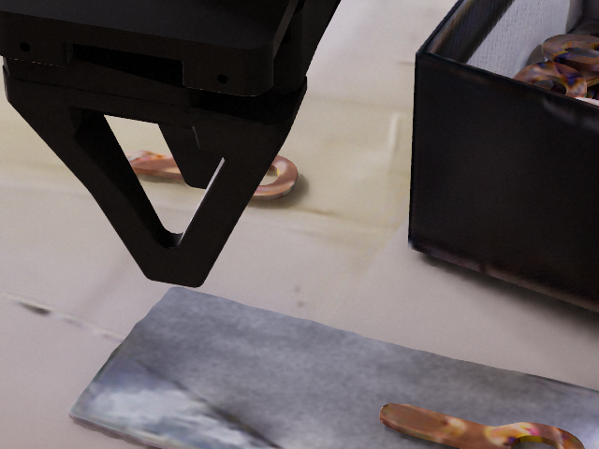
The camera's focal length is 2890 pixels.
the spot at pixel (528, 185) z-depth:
75.8 cm
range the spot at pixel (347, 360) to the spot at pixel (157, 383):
5.0 cm
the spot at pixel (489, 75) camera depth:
74.2 cm
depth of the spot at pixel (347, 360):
75.7 cm
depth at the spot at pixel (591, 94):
82.9 cm
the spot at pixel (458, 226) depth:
77.9 cm
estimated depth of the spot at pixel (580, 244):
76.2 cm
